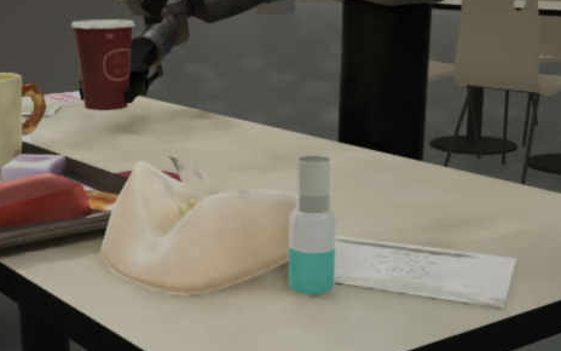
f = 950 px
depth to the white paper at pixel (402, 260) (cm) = 80.8
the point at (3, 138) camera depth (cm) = 109.7
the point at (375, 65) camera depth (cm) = 136.5
